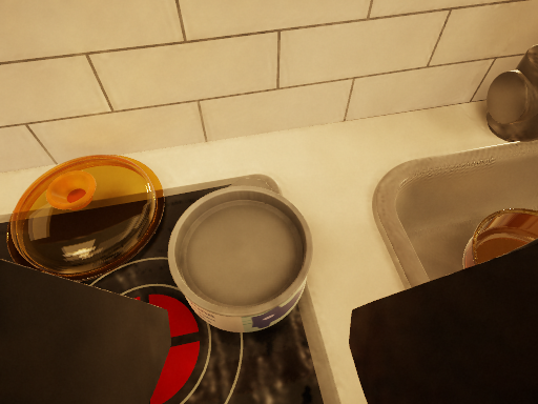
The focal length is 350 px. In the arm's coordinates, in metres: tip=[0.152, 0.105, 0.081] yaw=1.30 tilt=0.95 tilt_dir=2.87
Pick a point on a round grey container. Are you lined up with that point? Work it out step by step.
Round grey container: pixel (227, 270)
Spot straight below the gripper: (264, 370)
Offset right in the picture ≈ -0.017 m
Offset up in the picture ≈ 0.039 m
Picture right, in the arm's axes = (cos(yaw), sin(yaw)) = (cos(1.30), sin(1.30)) = (0.267, 0.964)
Picture up, in the arm's axes = (-sin(yaw), cos(yaw)) = (-0.964, 0.267)
Move = offset right · picture right + offset up · picture up = -0.017 · (0.267, 0.964) + 0.039 · (-0.964, 0.267) = (-0.042, -0.006) m
New position = tip + move = (0.152, 0.105) + (-0.042, -0.006) = (0.110, 0.099) m
Length of the move = √((-0.042)² + (-0.006)²) = 0.042 m
Lined up (within 0.02 m)? 0.042 ≥ 0.02, so no
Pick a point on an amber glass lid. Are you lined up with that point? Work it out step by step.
Amber glass lid: pixel (67, 215)
Spot straight below the gripper: (264, 370)
Offset right in the picture ≈ -0.102 m
Offset up in the picture ≈ 0.071 m
Picture right, in the arm's axes = (cos(yaw), sin(yaw)) = (cos(1.30), sin(1.30)) = (0.267, 0.964)
Picture up, in the arm's axes = (-sin(yaw), cos(yaw)) = (-0.964, 0.267)
Move = offset right · picture right + offset up · picture up = -0.102 · (0.267, 0.964) + 0.071 · (-0.964, 0.267) = (-0.096, -0.079) m
New position = tip + move = (0.152, 0.105) + (-0.096, -0.079) = (0.056, 0.026) m
Length of the move = √((-0.096)² + (-0.079)²) = 0.124 m
Lined up (within 0.02 m)? 0.124 ≥ 0.02, so no
